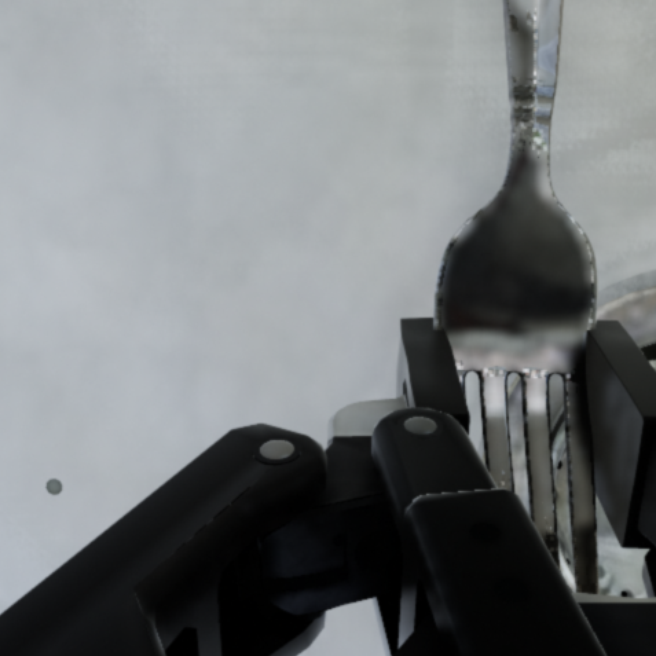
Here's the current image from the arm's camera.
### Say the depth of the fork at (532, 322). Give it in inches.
About 6.3 inches

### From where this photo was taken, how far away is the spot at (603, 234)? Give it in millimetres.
About 242 millimetres

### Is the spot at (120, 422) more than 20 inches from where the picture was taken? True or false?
False

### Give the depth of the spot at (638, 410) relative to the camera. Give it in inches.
About 5.3 inches

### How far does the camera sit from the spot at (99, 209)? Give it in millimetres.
About 239 millimetres

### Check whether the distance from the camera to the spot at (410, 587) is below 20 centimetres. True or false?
True

